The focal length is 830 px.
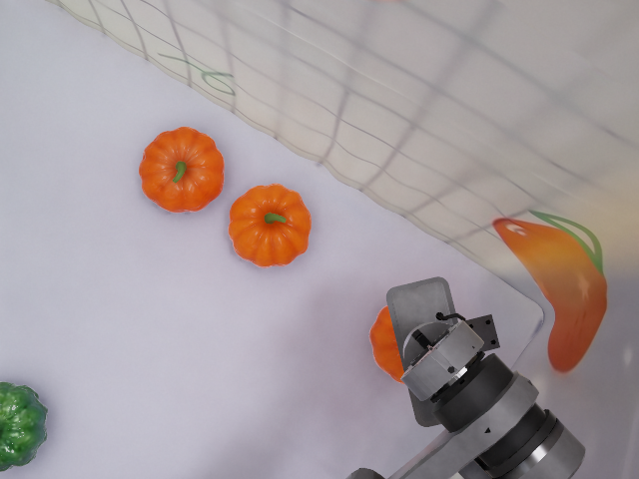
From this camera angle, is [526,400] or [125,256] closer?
[526,400]

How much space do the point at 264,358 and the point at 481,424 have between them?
44.3 cm

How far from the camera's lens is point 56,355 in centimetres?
81.5

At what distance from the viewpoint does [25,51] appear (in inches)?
33.59

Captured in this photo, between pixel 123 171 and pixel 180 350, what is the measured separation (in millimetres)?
192

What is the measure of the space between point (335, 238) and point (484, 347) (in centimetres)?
25.0

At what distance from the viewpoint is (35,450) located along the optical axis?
77.3cm

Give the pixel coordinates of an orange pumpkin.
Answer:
(178,158)

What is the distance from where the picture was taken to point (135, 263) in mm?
833

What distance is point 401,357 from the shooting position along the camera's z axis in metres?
0.567

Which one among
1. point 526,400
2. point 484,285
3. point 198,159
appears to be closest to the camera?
point 526,400

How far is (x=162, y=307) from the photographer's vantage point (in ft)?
2.722

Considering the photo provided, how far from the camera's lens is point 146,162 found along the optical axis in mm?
803

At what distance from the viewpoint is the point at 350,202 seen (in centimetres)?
86.0

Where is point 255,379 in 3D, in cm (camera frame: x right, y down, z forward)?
(-6.4, 14.0, 82.8)

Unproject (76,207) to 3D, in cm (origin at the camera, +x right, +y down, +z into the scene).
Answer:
(-24.6, -3.3, 83.6)

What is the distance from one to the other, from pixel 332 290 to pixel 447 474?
1.403 feet
